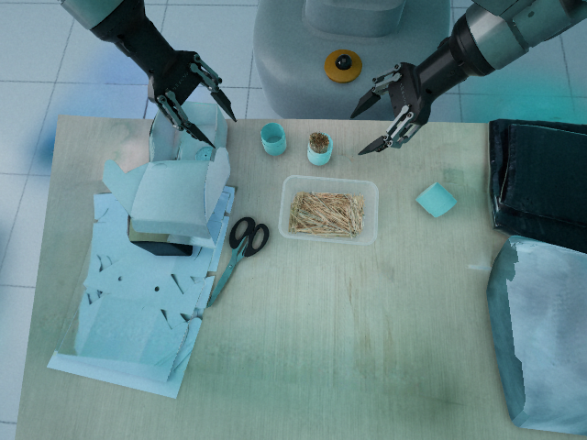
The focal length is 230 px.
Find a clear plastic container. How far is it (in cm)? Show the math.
Position in the image: (365, 238)
Opposite edges: (280, 205), (377, 214)
Apparent size = √((377 - 280)² + (214 - 205)²) = 97 px
Real size ≈ 17.9 cm
Distance from the camera = focal length · real size / apparent size = 230 · 17.9 / 97 = 42.4 cm
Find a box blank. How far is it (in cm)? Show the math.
Position in the image: (128, 301)
Opposite edges: (86, 277), (194, 308)
Apparent size = √((194 - 86)² + (308 - 277)²) = 112 px
Real size ≈ 24.1 cm
Distance from the camera = focal length · real size / apparent size = 230 · 24.1 / 112 = 49.5 cm
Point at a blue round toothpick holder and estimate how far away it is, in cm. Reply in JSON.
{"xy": [316, 159], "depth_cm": 48.5}
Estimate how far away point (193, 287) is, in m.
0.47
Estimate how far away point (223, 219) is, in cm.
50.0
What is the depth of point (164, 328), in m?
0.46
